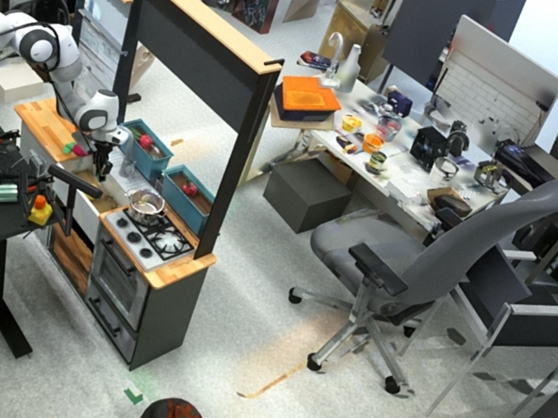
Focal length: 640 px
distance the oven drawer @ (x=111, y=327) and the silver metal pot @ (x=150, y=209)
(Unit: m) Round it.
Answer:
0.5 m
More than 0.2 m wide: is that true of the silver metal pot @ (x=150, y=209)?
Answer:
nope
